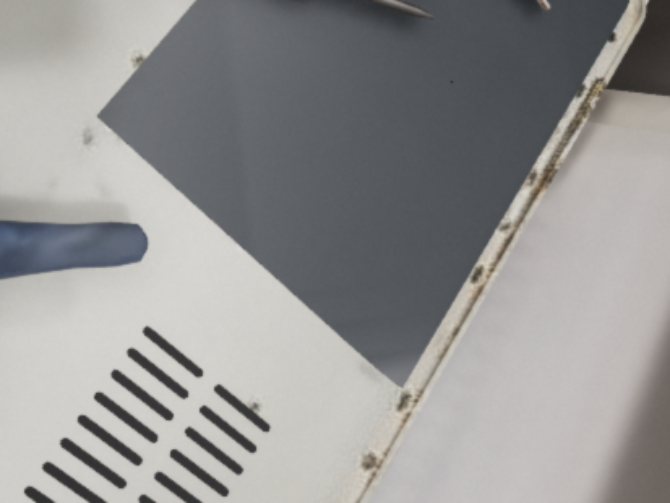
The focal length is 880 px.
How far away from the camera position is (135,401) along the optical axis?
9.25 inches

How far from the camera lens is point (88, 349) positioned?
0.228 m

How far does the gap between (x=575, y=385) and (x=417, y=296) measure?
5.4 centimetres

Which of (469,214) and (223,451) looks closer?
(223,451)

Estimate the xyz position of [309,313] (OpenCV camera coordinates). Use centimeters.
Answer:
(-0.8, 1.9, 26.4)

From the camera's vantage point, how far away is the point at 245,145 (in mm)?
253

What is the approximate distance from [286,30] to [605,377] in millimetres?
141

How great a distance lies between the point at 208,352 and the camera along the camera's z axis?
9.71 inches

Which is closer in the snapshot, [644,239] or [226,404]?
[226,404]

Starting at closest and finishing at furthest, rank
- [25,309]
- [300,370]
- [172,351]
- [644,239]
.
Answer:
[25,309]
[172,351]
[300,370]
[644,239]

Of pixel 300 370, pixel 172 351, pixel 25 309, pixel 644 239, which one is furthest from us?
pixel 644 239

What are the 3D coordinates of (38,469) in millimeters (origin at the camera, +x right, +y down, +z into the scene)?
(-74, 55, 221)

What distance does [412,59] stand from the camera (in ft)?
0.935

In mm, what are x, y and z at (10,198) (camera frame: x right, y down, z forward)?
(-81, -13, 218)

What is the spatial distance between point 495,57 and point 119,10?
13.4 centimetres

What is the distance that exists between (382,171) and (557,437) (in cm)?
9.5

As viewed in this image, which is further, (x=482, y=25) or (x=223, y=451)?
(x=482, y=25)

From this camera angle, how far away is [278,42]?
259mm

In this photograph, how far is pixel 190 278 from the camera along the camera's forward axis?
24.4 centimetres

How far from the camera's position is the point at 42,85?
0.729 feet

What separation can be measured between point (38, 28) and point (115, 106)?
0.092 feet

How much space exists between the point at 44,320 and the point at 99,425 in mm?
31

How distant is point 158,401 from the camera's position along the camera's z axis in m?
0.238
